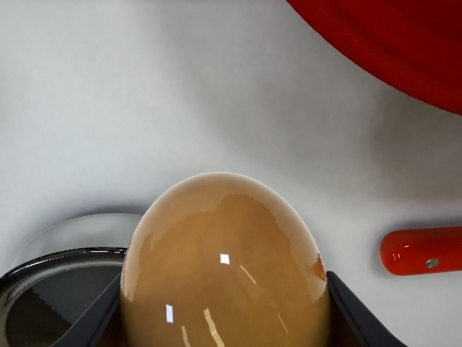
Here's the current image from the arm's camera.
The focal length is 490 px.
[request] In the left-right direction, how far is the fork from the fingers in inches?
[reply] 3.0 in to the right
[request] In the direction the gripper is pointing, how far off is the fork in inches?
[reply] About 2.3 in
